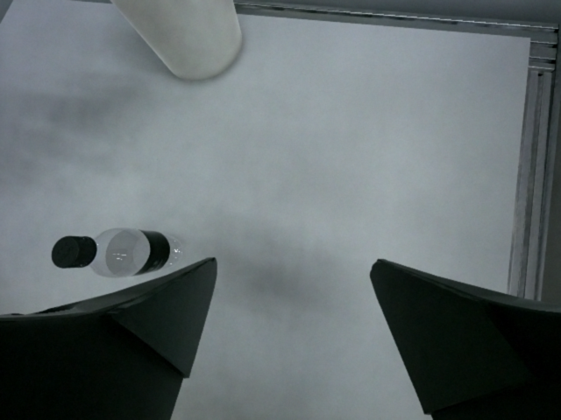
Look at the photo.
Determine the distance from pixel (121, 176) to the small clear plastic bottle at (115, 261).
[1] 9.1 inches [2] 16.9 inches [3] 58.0 inches [4] 31.3 inches
1
Along the viewing direction, how far away is pixel (277, 374)?
[1] 11.8 inches [2] 8.0 inches
1
Need depth of pixel (95, 166) from the camera.
[1] 3.8 inches [2] 16.0 inches [3] 7.8 inches [4] 1.8 inches
2
how far apart pixel (108, 101) and pixel (424, 321)
[1] 23.3 inches [2] 34.4 inches
1
